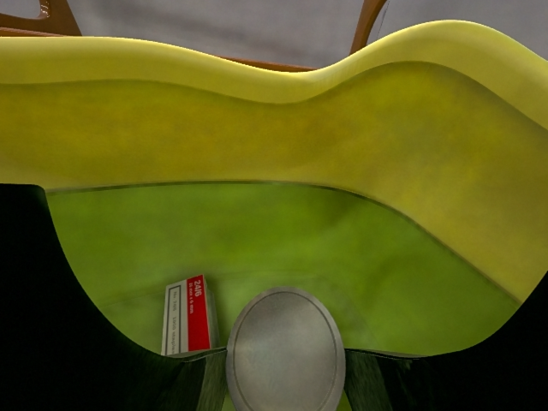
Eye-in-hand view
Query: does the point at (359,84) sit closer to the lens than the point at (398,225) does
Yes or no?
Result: yes
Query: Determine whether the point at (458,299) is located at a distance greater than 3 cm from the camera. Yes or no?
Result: yes
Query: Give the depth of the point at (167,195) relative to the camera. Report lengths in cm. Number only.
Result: 11.0
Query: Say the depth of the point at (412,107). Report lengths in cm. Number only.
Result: 7.6
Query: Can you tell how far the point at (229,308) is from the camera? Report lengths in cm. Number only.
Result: 13.0
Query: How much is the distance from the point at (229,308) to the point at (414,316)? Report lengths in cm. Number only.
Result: 12.4
